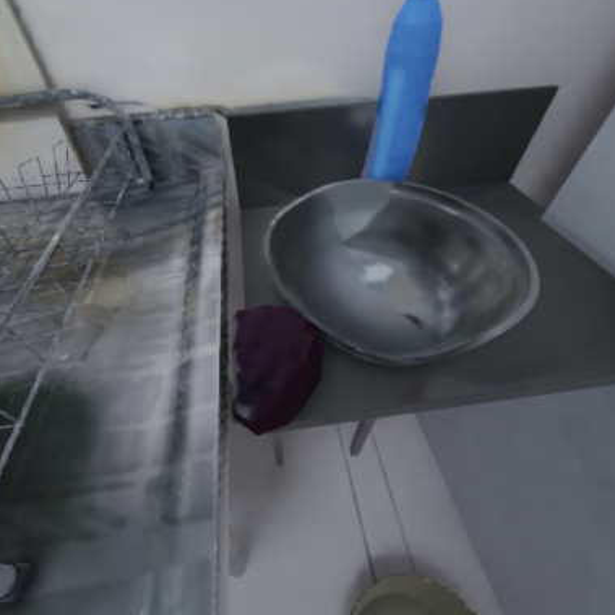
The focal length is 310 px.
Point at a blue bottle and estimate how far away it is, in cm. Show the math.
Location: (396, 99)
Opposite edges: (379, 83), (429, 92)
Apparent size = √((429 - 379)² + (92 - 83)²) = 51 px
True size ≈ 6.0 cm
Depth = focal length · true size / apparent size = 310 · 6.0 / 51 = 36.5 cm
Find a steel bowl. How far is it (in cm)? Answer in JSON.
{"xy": [352, 278], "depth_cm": 43.1}
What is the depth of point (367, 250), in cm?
46.1
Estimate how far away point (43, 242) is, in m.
0.408
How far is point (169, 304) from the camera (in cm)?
32.3
